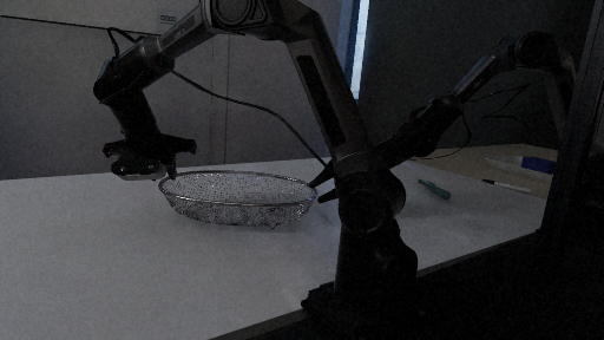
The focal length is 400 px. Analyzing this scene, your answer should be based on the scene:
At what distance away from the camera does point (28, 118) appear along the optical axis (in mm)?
1276

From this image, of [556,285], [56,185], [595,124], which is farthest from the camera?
[56,185]

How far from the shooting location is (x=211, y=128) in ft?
5.36

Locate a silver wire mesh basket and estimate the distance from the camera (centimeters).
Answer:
(248, 206), 69.4 centimeters

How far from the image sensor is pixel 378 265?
0.45 m

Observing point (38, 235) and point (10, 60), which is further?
point (10, 60)

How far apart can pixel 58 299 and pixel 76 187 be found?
0.48 m

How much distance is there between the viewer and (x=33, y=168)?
131.7 centimetres

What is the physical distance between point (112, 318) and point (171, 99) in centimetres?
116.2

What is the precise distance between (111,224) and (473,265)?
2.092ft

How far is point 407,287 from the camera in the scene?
0.47m

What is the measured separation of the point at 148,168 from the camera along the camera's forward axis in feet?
2.12

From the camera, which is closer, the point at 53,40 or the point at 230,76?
the point at 53,40

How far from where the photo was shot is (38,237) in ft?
2.15

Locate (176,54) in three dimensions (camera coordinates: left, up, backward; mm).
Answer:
(176, 161, -564)

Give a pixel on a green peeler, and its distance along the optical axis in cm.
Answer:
[431,185], 111.8 cm

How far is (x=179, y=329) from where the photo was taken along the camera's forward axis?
0.46 m

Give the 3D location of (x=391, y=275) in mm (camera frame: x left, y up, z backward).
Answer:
(-99, -117, -447)

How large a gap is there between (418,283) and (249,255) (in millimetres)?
266
